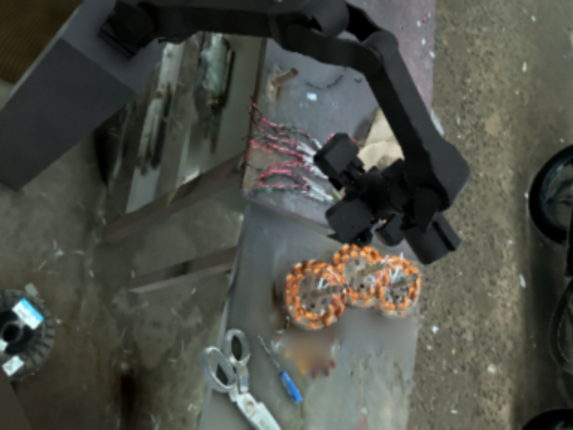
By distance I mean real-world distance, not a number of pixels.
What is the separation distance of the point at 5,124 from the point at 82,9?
0.384 meters

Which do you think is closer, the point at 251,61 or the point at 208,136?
the point at 208,136

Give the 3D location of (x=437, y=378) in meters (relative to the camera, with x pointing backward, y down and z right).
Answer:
(-2.668, 0.654, 0.606)

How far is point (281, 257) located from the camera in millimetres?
1189

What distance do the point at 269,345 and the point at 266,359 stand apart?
2.3 cm

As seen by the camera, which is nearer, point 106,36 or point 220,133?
point 106,36

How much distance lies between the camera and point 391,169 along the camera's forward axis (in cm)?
86.4

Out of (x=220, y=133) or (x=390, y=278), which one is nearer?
(x=390, y=278)

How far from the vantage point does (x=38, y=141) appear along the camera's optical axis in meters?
1.299

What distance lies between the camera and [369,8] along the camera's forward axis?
142.7 centimetres

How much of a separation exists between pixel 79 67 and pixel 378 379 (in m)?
0.773

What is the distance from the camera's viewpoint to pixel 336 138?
3.152 feet

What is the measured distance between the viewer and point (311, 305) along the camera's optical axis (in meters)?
1.172

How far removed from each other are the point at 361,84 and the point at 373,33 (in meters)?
0.579

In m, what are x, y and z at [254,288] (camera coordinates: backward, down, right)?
(-1.140, 0.127, -0.055)

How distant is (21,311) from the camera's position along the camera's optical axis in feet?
4.314

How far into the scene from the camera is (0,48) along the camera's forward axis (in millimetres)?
1540
